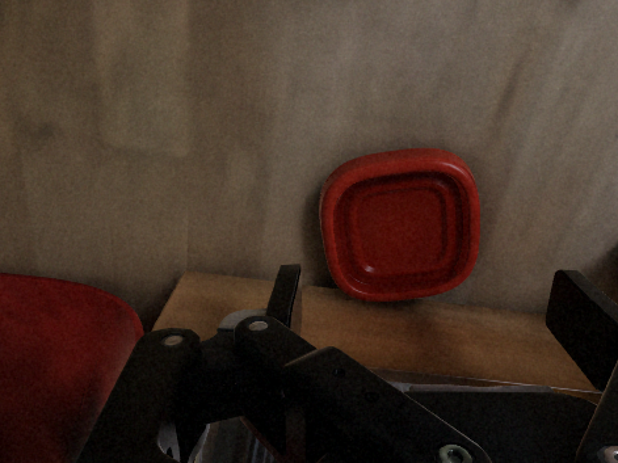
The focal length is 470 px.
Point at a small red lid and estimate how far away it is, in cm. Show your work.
Location: (424, 236)
Endpoints: (321, 234), (480, 215)
Apparent span = sqrt((480 - 321)**2 + (234 - 215)**2) = 160 px
Physical span ~ 6.6 cm
Distance from the camera = focal length * physical span / apparent span = 470 * 6.6 / 160 = 19.4 cm
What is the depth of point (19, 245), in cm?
21.2
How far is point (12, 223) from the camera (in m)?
0.21
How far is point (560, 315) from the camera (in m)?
0.15
